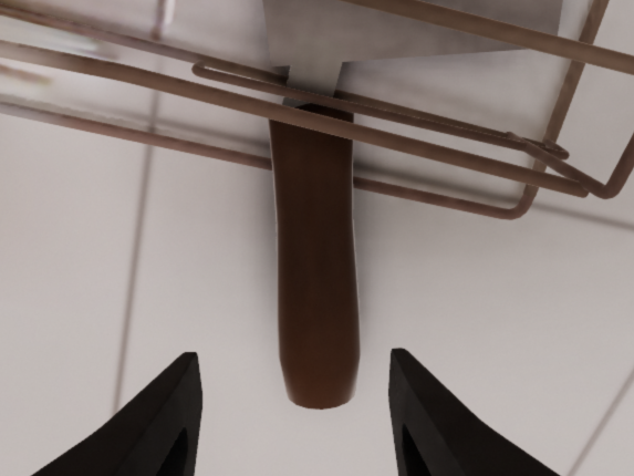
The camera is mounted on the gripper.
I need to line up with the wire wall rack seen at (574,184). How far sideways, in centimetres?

Right: 7 cm.

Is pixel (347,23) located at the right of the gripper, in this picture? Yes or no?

Yes.

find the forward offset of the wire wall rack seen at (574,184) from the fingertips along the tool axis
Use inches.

1 in.

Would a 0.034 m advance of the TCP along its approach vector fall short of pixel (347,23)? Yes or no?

Yes.

